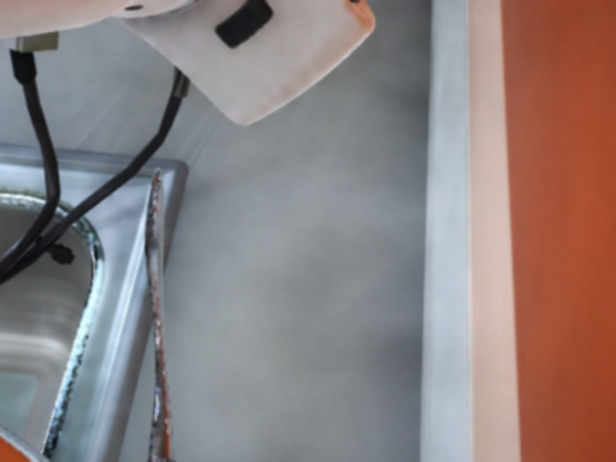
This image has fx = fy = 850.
Between the spot at (574, 377) and the spot at (98, 252), which is further from where the shot was taken? Tell me briefly.

The spot at (98, 252), by depth.

How much deeper does the spot at (431, 390) sit in the image than the spot at (456, 349)? Round it. Answer in a sentence.

The spot at (431, 390) sits 5 cm further back.

the spot at (389, 344) or the spot at (76, 86) nearer to camera
Answer in a sentence.

It's the spot at (389, 344).

How far away from the viewer does the spot at (401, 350) sit? Round it. Answer in a sentence.

The spot at (401, 350) sits about 38 cm away.

Compute the norm of the vector from the spot at (389, 344) to the spot at (76, 86). Round it. Tell me briefly.

About 23 cm, straight-line.

Could you tell me how far apart the spot at (401, 350) and the spot at (431, 390) really are? Round it. Tell me briefly.

5 cm or so.

So how far is the spot at (574, 377) from the spot at (98, 252)? Round it. Tell me briefly.

Close to 26 cm.

